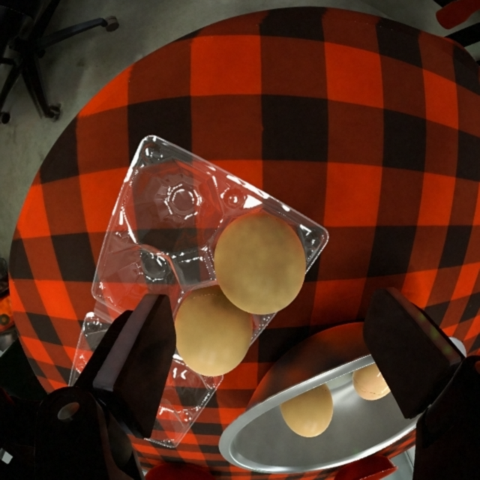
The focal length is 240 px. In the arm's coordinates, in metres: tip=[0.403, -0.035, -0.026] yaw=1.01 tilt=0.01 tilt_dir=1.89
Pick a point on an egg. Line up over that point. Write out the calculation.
Egg: at (261, 262)
Where the gripper would land: (269, 291)
Offset right in the picture ≈ -0.003 m
Offset up in the picture ≈ 0.010 m
Picture right, in the arm's axes = (cos(yaw), sin(yaw)) = (cos(1.01), sin(1.01)) = (0.532, 0.847)
Picture up, in the arm's axes = (-sin(yaw), cos(yaw)) = (-0.847, 0.532)
Move = offset right · picture right + offset up · picture up = -0.003 · (0.532, 0.847) + 0.010 · (-0.847, 0.532) = (-0.010, 0.003) m
Target = tip + move = (0.403, -0.035) + (-0.010, 0.003) = (0.393, -0.032) m
Distance to move = √((-0.010)² + 0.003²) = 0.010 m
Lined up before moving (within 0.02 m)? 0.010 < 0.02, so yes
